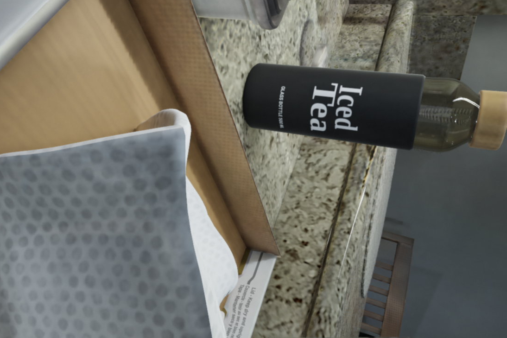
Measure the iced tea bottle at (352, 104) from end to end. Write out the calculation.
Real span ≈ 20.4 cm
Edge pixels: (243, 91), (476, 120)
Span in pixels = √((476 − 243)² + (120 − 91)²) = 235 px
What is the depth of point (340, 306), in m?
0.51
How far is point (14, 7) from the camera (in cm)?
15.3
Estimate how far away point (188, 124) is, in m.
0.13
